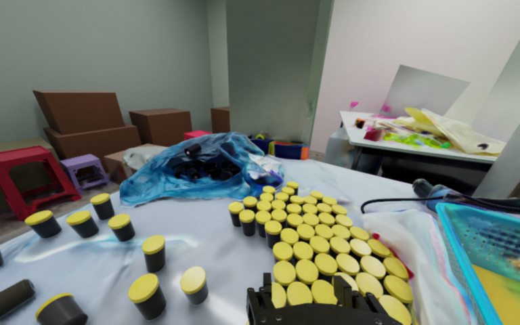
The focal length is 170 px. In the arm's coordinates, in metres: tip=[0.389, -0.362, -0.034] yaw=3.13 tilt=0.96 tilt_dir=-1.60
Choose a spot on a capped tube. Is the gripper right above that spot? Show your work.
Capped tube: pixel (189, 282)
Going straight down, the gripper lands at: (294, 319)
Error right in the image ≈ -0.133 m
Error up in the image ≈ 0.032 m
Image right, in the arm's axes = (cos(yaw), sin(yaw)) = (cos(3.13), sin(3.13)) = (-1.000, 0.012)
Image up, in the arm's axes = (-sin(yaw), cos(yaw)) = (-0.012, -1.000)
Move = error right · image right + error up · image up = -0.133 · (-1.000, 0.012) + 0.032 · (-0.012, -1.000) = (0.133, -0.034) m
New position = tip + move = (0.389, -0.362) + (0.133, -0.034) = (0.522, -0.396) m
Distance to move = √(0.133² + (-0.034)²) = 0.137 m
Lined up (within 0.02 m)? 0.137 ≥ 0.02, so no
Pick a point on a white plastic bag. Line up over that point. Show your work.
White plastic bag: pixel (408, 240)
Going straight down, the gripper lands at: (294, 319)
Error right in the image ≈ 0.189 m
Error up in the image ≈ 0.093 m
Image right, in the arm's axes = (cos(yaw), sin(yaw)) = (cos(3.13), sin(3.13)) = (-1.000, 0.012)
Image up, in the arm's axes = (-sin(yaw), cos(yaw)) = (-0.012, -1.000)
Move = error right · image right + error up · image up = 0.189 · (-1.000, 0.012) + 0.093 · (-0.012, -1.000) = (-0.190, -0.091) m
New position = tip + move = (0.389, -0.362) + (-0.190, -0.091) = (0.199, -0.453) m
Distance to move = √((-0.190)² + (-0.091)²) = 0.211 m
Lined up already (within 0.02 m)? 0.211 ≥ 0.02, so no
